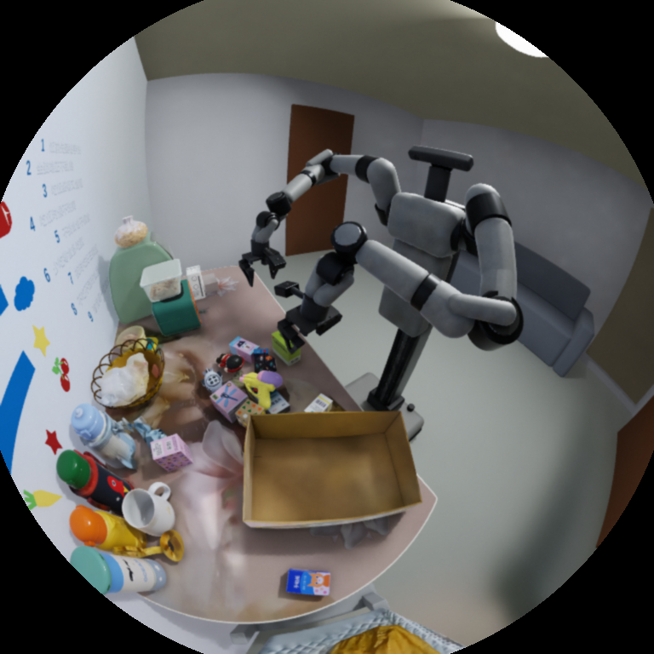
Operator: What's the camera depth reading for the yellow basket located at (123, 360)?
[A] 196.2cm
[B] 83.8cm
[C] 54.7cm
[D] 128.2cm
Robot: C
Operator: Need the closer of the clear food container located at (152, 280) and the pink toy box located at (224, 395) to the camera.
[A] the pink toy box
[B] the clear food container
Robot: A
Operator: How far from the camera would you say the point at (502, 292) is?
[A] 30.3cm
[B] 58.9cm
Robot: A
Operator: which is deeper the white mug located at (146, 507) or the point at (140, 375)
[A] the white mug located at (146, 507)
[B] the point at (140, 375)
Robot: B
Operator: How much farther away does the yellow purple water pistol located at (259, 382) sit than the point at (298, 347)?
[A] 9.1cm
[B] 14.6cm
[C] 3.5cm
[D] 5.7cm
Robot: A
